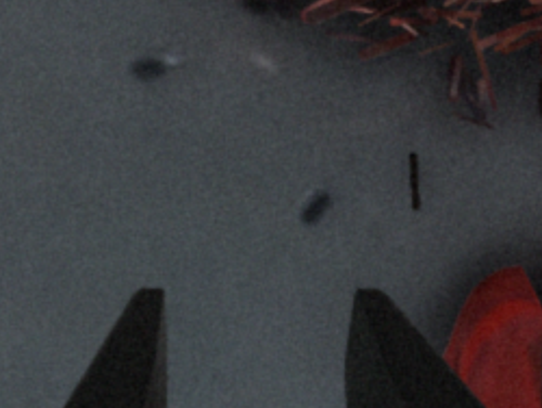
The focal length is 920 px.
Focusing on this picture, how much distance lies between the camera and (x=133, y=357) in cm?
8.6

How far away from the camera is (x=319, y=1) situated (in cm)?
14.5

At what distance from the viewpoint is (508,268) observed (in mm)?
171

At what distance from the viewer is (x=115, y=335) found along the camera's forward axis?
9.0 cm

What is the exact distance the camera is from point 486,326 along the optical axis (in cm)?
16.4

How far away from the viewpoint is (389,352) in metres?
0.088

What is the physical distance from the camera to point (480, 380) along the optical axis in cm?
16.7

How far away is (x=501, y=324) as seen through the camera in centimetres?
16.2

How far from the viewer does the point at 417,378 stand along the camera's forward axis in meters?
0.083
